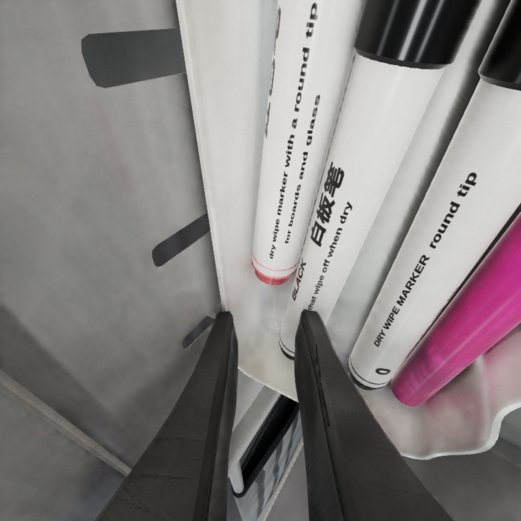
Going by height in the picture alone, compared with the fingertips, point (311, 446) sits lower.
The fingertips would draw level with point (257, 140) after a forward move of 1.8 cm.
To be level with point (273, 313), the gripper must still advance 2.5 cm.
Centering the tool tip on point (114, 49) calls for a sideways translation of 16.9 cm left.
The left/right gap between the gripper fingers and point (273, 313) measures 0.4 cm right.
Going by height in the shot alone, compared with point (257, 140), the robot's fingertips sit lower.
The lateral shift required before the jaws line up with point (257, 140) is 0.3 cm left.
